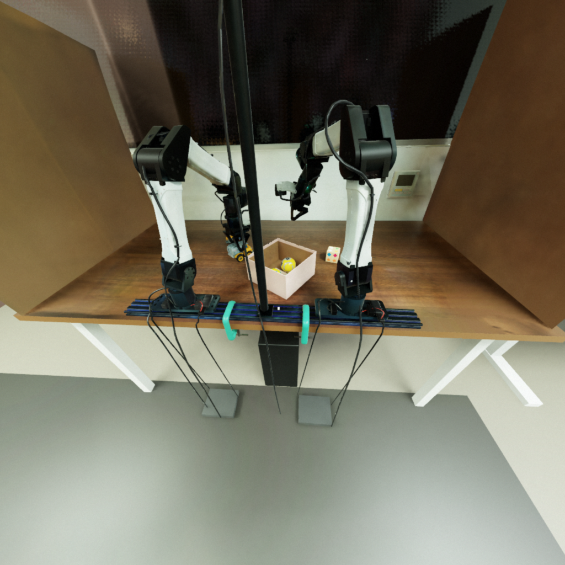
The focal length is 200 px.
Euclidean distance the cable at <220, 56> to point <321, 44> = 876 millimetres
point <291, 209> depth beyond the cable at <220, 56> = 484 millimetres
real distance point <291, 209> to point <354, 116> = 392 millimetres
point <265, 217> or point <76, 317> farther away = Point <265, 217>
point <133, 369> observed depth = 1037 millimetres
depth to point <382, 246> = 944 millimetres
est. distance point <265, 217> to point <133, 369> = 1097 millimetres
